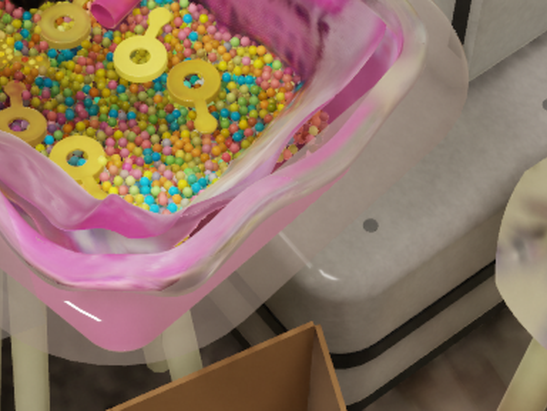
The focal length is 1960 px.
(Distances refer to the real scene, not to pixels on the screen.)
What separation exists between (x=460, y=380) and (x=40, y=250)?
0.820m

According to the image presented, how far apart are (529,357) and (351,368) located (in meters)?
0.143

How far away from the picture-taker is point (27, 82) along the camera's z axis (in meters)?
1.179

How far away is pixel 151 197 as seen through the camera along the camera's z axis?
112.6 centimetres

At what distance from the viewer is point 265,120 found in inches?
45.91

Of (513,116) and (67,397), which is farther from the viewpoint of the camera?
(67,397)

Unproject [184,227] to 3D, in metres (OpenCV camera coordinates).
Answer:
(-0.049, 0.012, 1.074)

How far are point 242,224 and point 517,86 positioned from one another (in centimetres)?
60.3

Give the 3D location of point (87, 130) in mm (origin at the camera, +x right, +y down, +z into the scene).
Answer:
(-110, -44, 1157)

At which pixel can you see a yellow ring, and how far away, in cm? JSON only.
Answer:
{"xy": [211, 84], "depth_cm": 117.5}

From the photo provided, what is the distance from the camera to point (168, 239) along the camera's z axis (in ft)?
3.533

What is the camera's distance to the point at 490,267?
1.610 m

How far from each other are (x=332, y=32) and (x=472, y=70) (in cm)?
41.3

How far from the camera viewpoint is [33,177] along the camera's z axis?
1026 millimetres

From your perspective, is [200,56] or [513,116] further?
[513,116]

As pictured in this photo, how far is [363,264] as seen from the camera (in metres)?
1.483

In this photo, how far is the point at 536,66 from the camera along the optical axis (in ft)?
5.191

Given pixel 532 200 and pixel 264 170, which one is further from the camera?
pixel 532 200
